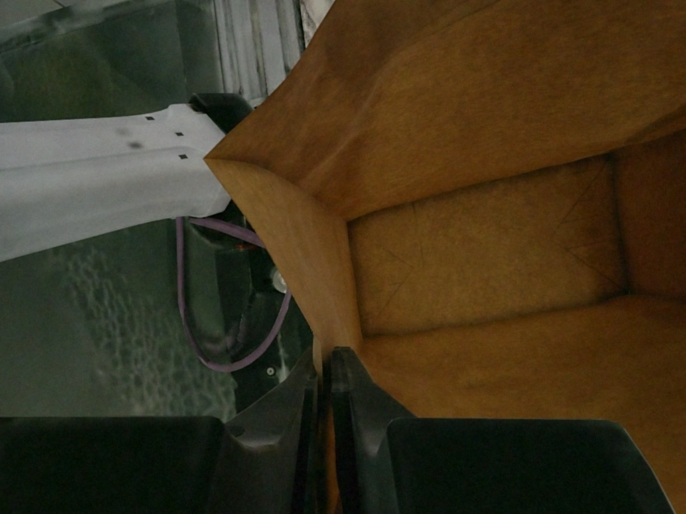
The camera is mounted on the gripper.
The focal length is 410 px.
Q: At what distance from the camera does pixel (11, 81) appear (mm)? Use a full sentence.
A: From where the picture was taken, pixel (11, 81) is about 503mm away.
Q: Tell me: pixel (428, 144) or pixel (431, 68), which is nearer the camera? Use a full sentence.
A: In this photo, of pixel (428, 144) and pixel (431, 68), the one closer to the camera is pixel (431, 68).
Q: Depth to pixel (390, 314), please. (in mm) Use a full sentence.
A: In this image, the depth of pixel (390, 314) is roughly 398mm.
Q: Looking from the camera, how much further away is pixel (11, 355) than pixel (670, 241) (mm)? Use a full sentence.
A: The difference in camera distance, pixel (11, 355) minus pixel (670, 241), is 197mm.
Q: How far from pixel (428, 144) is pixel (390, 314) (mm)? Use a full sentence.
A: Measured in 3D, the distance from pixel (390, 314) to pixel (428, 144) is 183mm.
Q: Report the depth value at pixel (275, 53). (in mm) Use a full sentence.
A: Pixel (275, 53) has a depth from the camera of 437mm.
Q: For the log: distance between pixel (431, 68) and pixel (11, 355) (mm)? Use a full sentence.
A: Going straight from pixel (431, 68) to pixel (11, 355) covers 581mm.
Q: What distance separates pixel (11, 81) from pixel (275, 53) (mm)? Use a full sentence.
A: A string stretched from pixel (11, 81) to pixel (275, 53) would measure 342mm.
